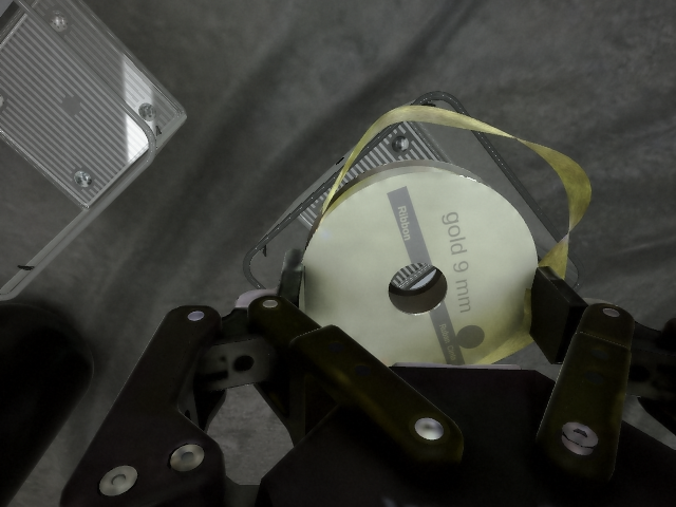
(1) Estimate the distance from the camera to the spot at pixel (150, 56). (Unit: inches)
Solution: 8.3 inches
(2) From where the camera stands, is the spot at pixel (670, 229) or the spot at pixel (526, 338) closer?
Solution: the spot at pixel (526, 338)
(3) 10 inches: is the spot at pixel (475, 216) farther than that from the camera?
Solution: no
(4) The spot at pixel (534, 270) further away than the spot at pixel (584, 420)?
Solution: yes
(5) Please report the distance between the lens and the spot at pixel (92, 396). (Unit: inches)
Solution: 11.6 inches
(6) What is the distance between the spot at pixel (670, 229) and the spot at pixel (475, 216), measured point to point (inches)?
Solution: 6.8 inches
